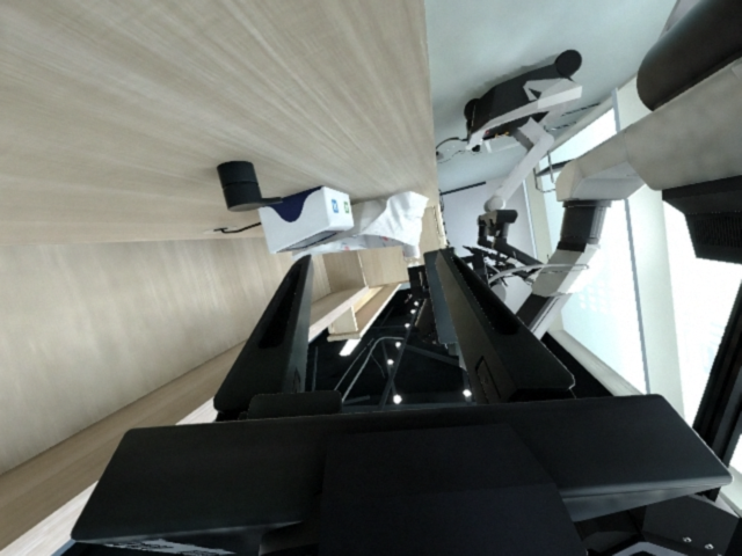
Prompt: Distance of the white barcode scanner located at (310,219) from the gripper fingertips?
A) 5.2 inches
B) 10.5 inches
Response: B) 10.5 inches

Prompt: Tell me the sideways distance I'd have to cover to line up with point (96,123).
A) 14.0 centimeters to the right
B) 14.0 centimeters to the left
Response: B) 14.0 centimeters to the left

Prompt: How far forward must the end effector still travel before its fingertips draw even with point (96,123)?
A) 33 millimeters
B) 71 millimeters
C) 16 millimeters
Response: B) 71 millimeters

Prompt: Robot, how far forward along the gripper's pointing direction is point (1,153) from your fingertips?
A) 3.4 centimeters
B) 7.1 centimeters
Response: B) 7.1 centimeters

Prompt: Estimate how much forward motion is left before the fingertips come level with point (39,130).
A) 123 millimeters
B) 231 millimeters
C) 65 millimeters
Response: C) 65 millimeters

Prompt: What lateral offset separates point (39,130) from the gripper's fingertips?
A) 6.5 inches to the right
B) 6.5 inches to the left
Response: B) 6.5 inches to the left

